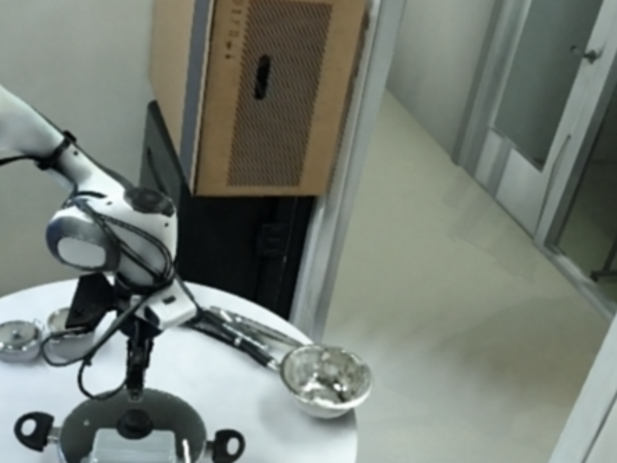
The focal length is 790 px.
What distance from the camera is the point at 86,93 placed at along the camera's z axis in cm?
250.4

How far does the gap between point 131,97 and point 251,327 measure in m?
1.066

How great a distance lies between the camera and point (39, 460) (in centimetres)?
142.1

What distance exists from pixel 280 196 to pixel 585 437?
3.804ft

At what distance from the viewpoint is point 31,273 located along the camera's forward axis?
2776mm

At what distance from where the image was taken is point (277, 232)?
7.054ft

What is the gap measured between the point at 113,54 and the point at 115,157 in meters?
0.347

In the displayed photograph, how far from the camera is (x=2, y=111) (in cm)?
108.7

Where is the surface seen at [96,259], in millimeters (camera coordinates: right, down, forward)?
(-298, 41, 1128)

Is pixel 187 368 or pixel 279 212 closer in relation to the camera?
pixel 187 368

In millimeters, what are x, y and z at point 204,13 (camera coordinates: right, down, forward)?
(-229, -484, 1785)

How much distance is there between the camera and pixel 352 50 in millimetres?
1865

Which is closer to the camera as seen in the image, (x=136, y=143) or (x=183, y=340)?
(x=183, y=340)

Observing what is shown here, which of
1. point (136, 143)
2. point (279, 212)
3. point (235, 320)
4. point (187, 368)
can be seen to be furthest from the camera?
point (136, 143)

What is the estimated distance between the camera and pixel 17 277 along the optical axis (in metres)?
2.768

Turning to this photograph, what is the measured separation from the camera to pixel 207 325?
1.832 meters

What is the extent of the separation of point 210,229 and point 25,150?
0.951 metres
